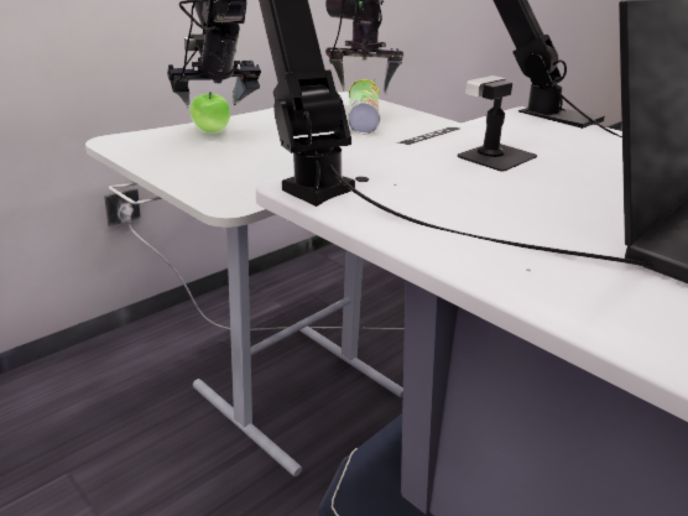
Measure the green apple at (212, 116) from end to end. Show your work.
Real span ≈ 8.4 cm
Endpoints: (201, 94), (220, 131)
Apparent span = √((220 − 201)² + (131 − 94)²) = 42 px
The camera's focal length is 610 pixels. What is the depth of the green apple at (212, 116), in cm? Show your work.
Depth = focal length × real span ÷ apparent span = 610 × 8.4 ÷ 42 = 122.0 cm
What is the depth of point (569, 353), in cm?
53.5
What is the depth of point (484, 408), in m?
0.909
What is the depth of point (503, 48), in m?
2.668
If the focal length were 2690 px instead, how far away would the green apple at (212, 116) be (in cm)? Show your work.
Depth = focal length × real span ÷ apparent span = 2690 × 8.4 ÷ 42 = 538.0 cm
